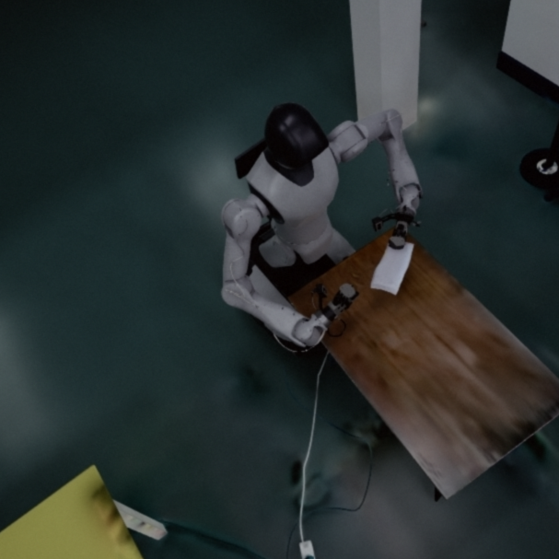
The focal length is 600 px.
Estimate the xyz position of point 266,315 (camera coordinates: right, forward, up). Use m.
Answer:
(-0.048, 2.245, -0.134)

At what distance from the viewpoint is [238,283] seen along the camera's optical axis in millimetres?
2212

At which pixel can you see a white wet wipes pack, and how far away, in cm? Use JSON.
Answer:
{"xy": [386, 273], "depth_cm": 232.2}

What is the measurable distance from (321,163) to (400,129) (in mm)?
479

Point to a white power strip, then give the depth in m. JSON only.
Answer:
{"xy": [307, 545], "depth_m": 2.685}

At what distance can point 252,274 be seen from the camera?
3.074 meters

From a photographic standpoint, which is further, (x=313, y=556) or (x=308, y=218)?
(x=313, y=556)

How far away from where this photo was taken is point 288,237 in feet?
7.925

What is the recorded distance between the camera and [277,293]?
298.8 cm

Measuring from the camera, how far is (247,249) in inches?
85.54

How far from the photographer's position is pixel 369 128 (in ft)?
7.415

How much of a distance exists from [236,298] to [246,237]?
0.245 meters

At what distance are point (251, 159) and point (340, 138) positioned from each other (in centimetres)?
33.9

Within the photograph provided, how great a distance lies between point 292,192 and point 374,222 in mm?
482

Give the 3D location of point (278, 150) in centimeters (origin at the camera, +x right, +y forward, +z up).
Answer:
(-0.3, 186.1, 39.9)

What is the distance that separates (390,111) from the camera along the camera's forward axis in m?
2.359

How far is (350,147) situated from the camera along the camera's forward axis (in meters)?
2.176

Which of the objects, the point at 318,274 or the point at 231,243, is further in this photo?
the point at 318,274

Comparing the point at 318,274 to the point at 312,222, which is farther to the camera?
the point at 318,274
